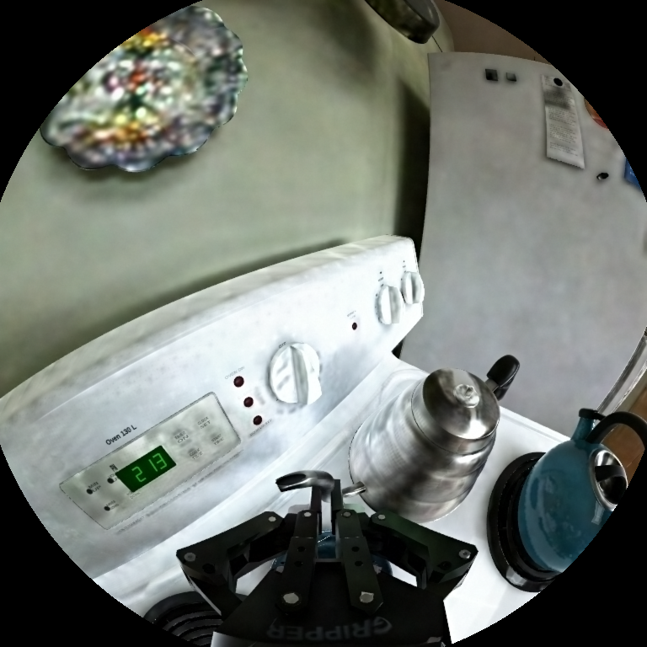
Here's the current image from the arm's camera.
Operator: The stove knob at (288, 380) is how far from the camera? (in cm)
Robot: The stove knob at (288, 380) lies at roughly 17.6cm from the camera.
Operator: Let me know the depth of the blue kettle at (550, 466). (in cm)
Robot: The scene depth at the blue kettle at (550, 466) is 15.6cm.
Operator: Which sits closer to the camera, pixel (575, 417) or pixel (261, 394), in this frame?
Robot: Between pixel (261, 394) and pixel (575, 417), the nearer to the camera turns out to be pixel (261, 394).
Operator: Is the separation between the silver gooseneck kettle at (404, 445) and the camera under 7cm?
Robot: Nope
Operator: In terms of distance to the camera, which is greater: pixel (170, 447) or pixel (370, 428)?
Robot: Out of pixel (170, 447) and pixel (370, 428), the one further from the camera is pixel (370, 428).
